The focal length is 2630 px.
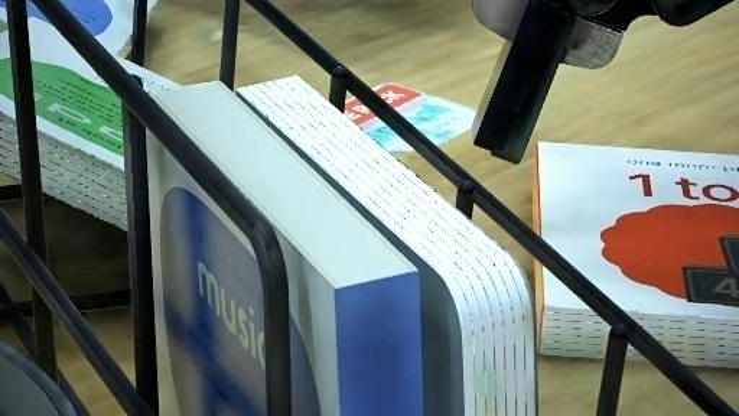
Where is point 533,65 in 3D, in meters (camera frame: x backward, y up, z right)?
(-0.604, 0.033, 0.038)

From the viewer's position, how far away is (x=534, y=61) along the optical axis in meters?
0.603

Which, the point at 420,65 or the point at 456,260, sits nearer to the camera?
the point at 456,260

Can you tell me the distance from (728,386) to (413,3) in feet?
0.856

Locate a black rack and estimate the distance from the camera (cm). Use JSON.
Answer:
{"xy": [134, 399], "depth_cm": 45.4}

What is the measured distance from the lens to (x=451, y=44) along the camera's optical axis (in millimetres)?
784

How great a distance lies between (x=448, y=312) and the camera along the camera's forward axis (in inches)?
15.13

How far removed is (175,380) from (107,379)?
0.012 metres

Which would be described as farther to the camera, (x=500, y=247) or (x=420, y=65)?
(x=420, y=65)

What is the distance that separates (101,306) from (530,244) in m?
0.122

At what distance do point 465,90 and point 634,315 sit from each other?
0.173 m

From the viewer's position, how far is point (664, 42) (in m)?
0.796

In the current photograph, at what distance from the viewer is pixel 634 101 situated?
2.453 feet

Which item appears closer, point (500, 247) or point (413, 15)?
point (500, 247)

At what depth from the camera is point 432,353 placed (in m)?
0.394

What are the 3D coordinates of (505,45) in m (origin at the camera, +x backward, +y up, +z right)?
(-0.617, 0.038, 0.032)

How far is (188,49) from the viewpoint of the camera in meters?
0.766

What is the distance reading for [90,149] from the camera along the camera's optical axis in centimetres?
57.4
